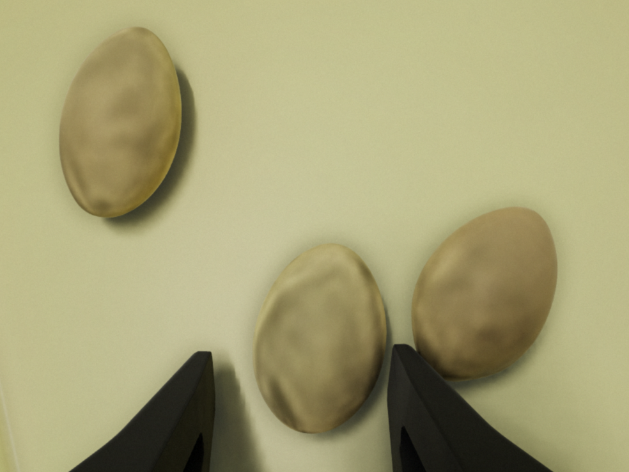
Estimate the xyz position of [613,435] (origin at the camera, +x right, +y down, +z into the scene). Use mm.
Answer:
(56, 38, 113)

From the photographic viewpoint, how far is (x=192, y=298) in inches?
4.96

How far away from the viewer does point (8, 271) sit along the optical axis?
0.428ft

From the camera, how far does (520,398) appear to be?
11.6cm

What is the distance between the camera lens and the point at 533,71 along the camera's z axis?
0.441 ft

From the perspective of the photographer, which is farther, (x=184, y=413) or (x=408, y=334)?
(x=408, y=334)

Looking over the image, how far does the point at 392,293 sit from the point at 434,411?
0.04 meters

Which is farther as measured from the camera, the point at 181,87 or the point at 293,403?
the point at 181,87

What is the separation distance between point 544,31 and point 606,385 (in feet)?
0.26

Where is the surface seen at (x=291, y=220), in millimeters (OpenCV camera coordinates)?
(-5, -3, 129)

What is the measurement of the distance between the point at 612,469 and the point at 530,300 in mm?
40

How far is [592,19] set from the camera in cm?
13.7

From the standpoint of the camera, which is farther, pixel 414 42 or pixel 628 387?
pixel 414 42

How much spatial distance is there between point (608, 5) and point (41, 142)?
0.13 metres

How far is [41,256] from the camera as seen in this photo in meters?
0.13

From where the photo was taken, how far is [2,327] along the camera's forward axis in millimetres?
127

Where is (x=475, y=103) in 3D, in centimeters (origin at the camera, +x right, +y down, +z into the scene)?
(3.6, -2.9, 13.3)

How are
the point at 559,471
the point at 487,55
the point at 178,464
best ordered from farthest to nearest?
the point at 487,55
the point at 559,471
the point at 178,464

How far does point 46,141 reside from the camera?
13.9cm

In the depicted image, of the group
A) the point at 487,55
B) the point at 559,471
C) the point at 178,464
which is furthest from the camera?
the point at 487,55

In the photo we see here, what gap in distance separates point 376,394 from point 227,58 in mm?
83

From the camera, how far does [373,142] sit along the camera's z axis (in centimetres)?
13.2
